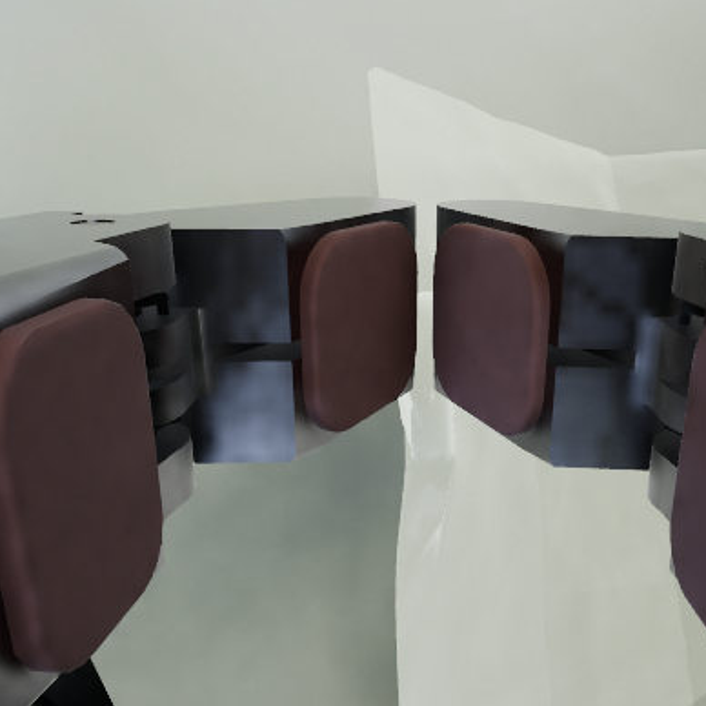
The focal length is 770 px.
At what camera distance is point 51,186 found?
0.232 metres

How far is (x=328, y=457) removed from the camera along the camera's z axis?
0.656 ft

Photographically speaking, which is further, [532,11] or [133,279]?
[532,11]

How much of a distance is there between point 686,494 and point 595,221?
52 millimetres

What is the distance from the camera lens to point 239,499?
0.652 feet

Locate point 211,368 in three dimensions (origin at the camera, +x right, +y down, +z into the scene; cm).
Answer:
(-1.9, 0.2, 10.7)

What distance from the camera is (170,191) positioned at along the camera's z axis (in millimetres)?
229

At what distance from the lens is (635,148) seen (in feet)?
0.726

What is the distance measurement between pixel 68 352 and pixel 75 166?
18.7 cm

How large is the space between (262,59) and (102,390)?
0.638ft

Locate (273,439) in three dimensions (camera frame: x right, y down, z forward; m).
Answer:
(-0.011, 0.012, 0.110)

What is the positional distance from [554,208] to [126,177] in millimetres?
144

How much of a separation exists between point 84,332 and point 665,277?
0.070m

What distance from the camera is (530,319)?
10.3 cm

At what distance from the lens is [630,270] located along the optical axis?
3.84 inches

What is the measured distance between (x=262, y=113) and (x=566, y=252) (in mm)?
157

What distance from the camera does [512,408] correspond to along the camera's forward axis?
110 mm

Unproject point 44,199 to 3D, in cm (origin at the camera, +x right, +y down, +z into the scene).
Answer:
(-8.6, -4.3, 23.1)

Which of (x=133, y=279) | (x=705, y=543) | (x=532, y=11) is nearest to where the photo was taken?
(x=705, y=543)

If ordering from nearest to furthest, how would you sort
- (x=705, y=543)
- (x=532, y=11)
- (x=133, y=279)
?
(x=705, y=543), (x=133, y=279), (x=532, y=11)

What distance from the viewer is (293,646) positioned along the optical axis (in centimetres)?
18.6

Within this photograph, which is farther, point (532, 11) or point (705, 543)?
point (532, 11)
